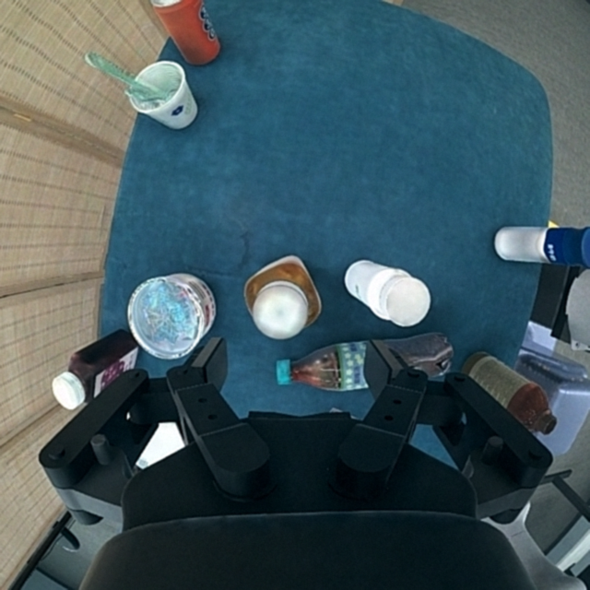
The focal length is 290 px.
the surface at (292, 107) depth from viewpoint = 34.2 cm.
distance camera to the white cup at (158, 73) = 26.5 cm.
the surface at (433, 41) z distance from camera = 31.5 cm.
